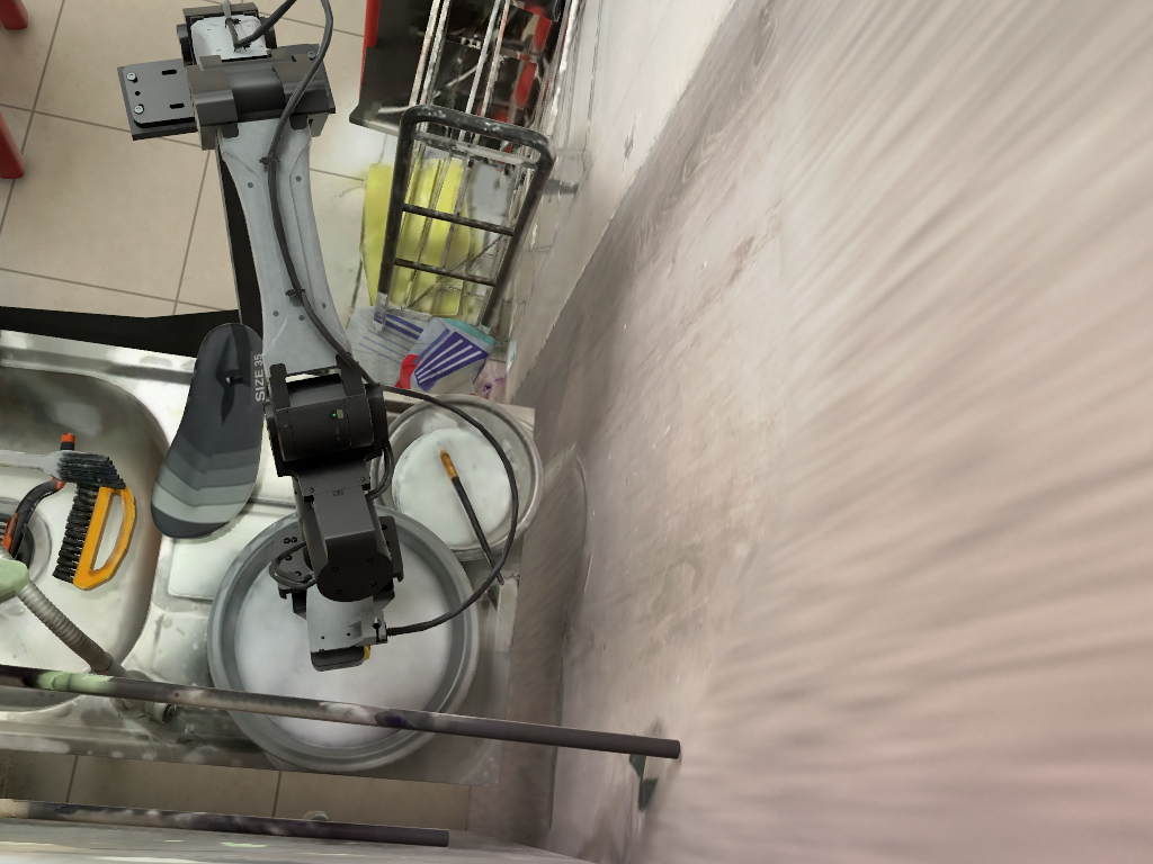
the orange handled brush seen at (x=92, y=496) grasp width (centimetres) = 6.6
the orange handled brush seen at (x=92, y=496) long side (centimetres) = 10.6
